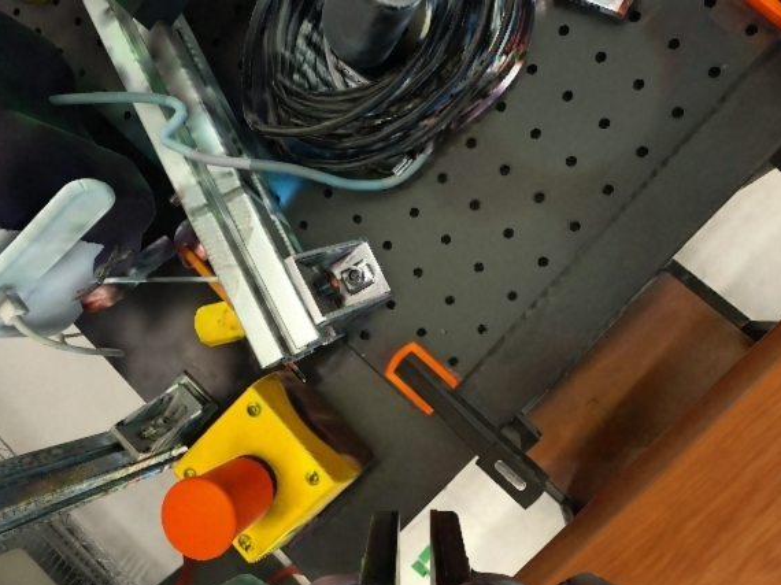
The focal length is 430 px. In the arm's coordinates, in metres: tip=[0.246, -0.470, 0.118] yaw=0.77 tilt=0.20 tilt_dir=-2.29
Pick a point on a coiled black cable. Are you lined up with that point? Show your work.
Coiled black cable: at (299, 21)
Spot straight below the gripper: (458, 429)
Error right in the picture: about -0.090 m
Error up in the picture: about 0.235 m
Picture right, in the arm's axes = (cos(yaw), sin(yaw)) = (cos(0.77), sin(0.77)) = (0.718, 0.696)
Picture up, in the arm's axes = (-sin(yaw), cos(yaw)) = (-0.696, 0.718)
Move = error right * picture right + error up * picture up = -0.090 * (0.718, 0.696) + 0.235 * (-0.696, 0.718) = (-0.228, 0.106) m
New position = tip + move = (0.246, -0.470) + (-0.228, 0.106) = (0.018, -0.364) m
Length of the move = sqrt((-0.228)^2 + 0.106^2) = 0.251 m
Lined up (within 0.02 m)? 0.251 >= 0.02, so no
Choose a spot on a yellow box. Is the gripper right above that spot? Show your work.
Yellow box: at (263, 511)
Spot straight below the gripper: (458, 429)
Error right in the picture: about -0.092 m
Error up in the picture: about -0.033 m
Picture right, in the arm's axes = (cos(yaw), sin(yaw)) = (cos(0.77), sin(0.77)) = (0.718, 0.696)
Picture up, in the arm's axes = (-sin(yaw), cos(yaw)) = (-0.696, 0.718)
Move = error right * picture right + error up * picture up = -0.092 * (0.718, 0.696) + (-0.033) * (-0.696, 0.718) = (-0.043, -0.088) m
New position = tip + move = (0.246, -0.470) + (-0.043, -0.088) = (0.203, -0.558) m
Length of the move = sqrt((-0.043)^2 + (-0.088)^2) = 0.098 m
Lined up (within 0.02 m)? 0.098 >= 0.02, so no
